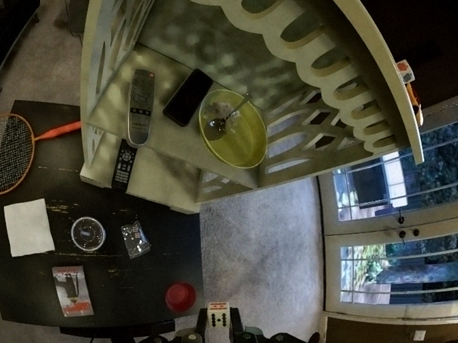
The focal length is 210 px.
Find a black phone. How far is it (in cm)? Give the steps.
Position in the image: (188, 102)
Edges: (177, 89), (200, 105)
Size in the image = √((200 − 177)² + (105 − 89)²) = 28 px
Actual size ≈ 5.5 cm
Depth = focal length × actual size / size in the image = 210 × 5.5 / 28 = 41.2 cm
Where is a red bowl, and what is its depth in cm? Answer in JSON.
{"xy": [180, 297], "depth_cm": 67.5}
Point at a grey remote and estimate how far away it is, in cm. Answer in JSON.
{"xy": [138, 120], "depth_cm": 31.4}
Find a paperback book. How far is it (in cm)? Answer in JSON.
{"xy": [68, 288], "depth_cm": 46.0}
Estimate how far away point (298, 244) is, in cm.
169.4
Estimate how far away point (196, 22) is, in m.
0.317
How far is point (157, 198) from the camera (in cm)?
64.2
